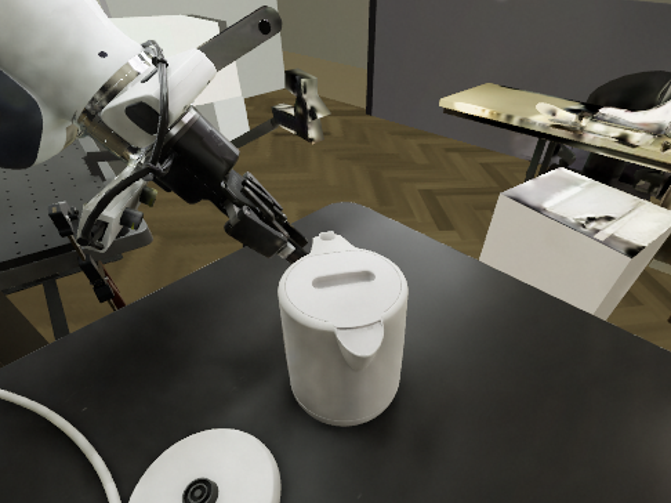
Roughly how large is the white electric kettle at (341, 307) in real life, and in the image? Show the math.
Actual span ≈ 19.8 cm
Edge pixels: (331, 425), (347, 241)
Span in the image = √((347 - 331)² + (425 - 241)²) = 185 px
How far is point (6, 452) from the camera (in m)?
0.352
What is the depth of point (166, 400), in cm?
40.3
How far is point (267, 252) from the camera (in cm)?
36.1
